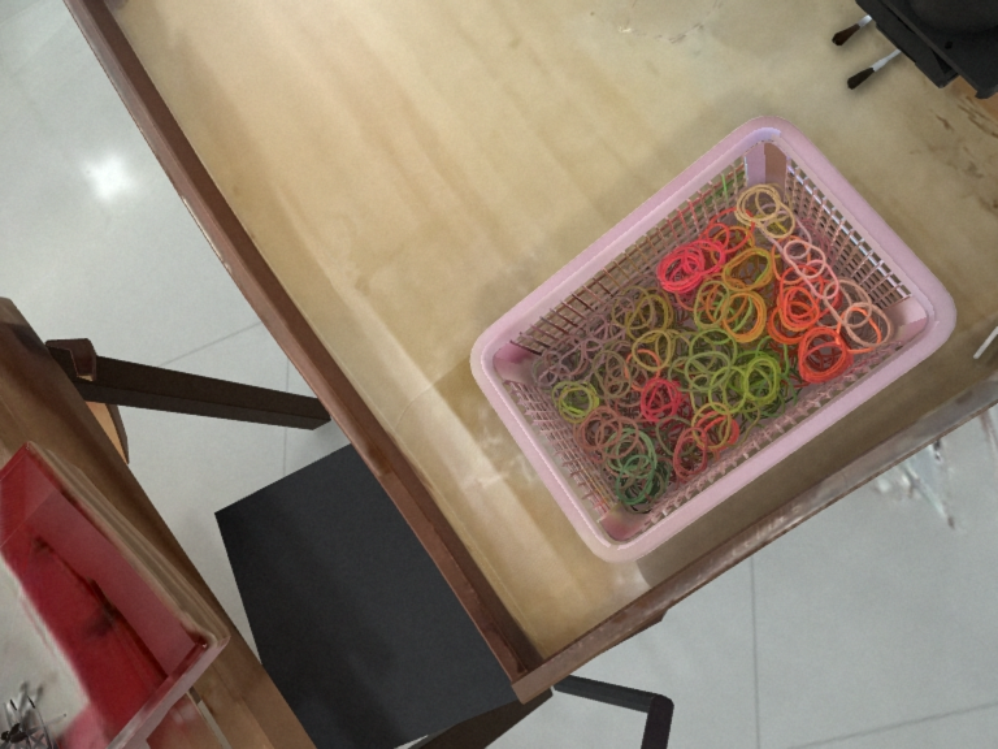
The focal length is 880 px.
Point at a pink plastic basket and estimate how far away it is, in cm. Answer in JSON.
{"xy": [506, 356], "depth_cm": 55.8}
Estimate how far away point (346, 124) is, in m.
0.68
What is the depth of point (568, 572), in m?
0.57
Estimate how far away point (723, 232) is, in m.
0.55
